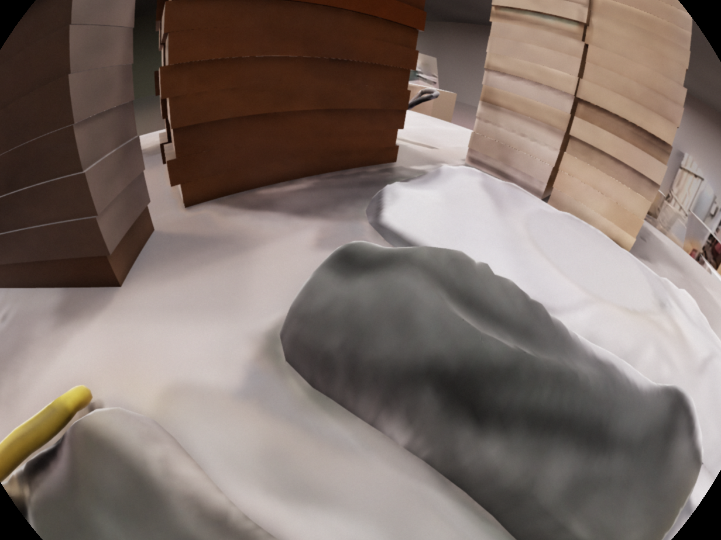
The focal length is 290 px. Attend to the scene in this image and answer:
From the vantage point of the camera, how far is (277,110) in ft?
0.481

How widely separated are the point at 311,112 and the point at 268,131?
31 millimetres

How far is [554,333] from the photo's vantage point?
0.063 m

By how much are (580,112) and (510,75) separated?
0.239 ft

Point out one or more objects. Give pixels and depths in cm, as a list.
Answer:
- brown board [376,139]: 21.0 cm
- tan board [500,63]: 19.5 cm
- crumpled grey glove [564,414]: 4.8 cm

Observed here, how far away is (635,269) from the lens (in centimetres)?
14.0

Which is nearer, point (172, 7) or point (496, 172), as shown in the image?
point (172, 7)

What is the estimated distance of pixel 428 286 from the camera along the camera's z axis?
62mm

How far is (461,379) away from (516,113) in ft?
0.852

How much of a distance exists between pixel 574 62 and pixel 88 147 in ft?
1.017

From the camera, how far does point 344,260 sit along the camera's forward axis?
8.1 centimetres

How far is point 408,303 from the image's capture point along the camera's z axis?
0.061 m

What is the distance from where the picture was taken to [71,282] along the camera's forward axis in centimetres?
8.4

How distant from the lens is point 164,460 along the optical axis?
42 millimetres

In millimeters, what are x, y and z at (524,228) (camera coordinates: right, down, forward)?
(102, -25, 158)

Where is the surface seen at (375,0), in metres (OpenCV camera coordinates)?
(0.010, -0.174, 0.128)

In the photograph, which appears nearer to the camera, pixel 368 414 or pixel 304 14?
pixel 368 414
